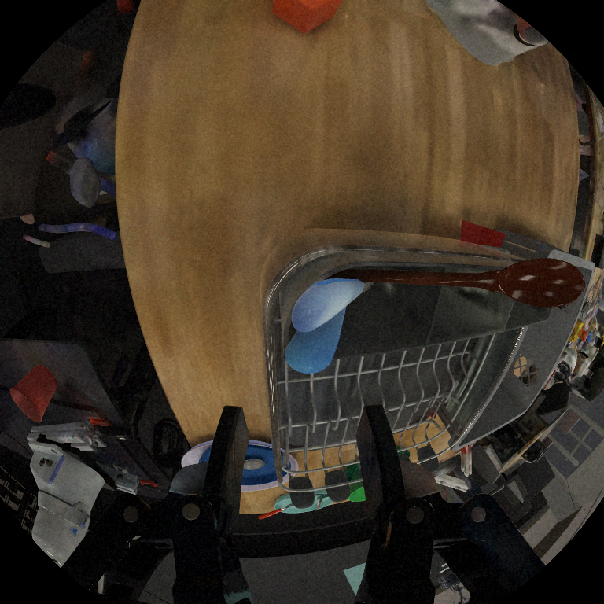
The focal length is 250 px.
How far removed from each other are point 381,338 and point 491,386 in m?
0.269

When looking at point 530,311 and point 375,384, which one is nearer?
point 530,311

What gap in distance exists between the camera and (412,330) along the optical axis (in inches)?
6.62

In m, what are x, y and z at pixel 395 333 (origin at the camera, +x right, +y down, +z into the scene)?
(0.066, 0.022, 0.164)

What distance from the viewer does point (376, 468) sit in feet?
0.204

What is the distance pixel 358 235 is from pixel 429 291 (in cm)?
6.7

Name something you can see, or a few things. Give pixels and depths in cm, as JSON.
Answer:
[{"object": "brown spoon", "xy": [551, 289], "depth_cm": 9.6}, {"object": "red cup", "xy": [39, 377], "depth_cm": 23.5}, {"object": "grey dish rack", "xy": [322, 398], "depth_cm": 33.3}]

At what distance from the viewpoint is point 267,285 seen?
0.520 ft

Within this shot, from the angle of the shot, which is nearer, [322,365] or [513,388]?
[322,365]

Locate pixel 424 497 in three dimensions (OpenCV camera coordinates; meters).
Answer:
(0.036, 0.057, 0.050)

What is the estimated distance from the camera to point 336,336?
13.6 centimetres

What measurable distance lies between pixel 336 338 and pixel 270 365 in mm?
65

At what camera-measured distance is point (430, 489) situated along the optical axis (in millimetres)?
52

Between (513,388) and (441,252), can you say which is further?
(513,388)

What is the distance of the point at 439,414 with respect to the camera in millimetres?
419

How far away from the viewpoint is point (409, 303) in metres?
0.173

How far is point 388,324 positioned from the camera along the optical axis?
17.5 centimetres

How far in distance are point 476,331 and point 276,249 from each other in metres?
0.177
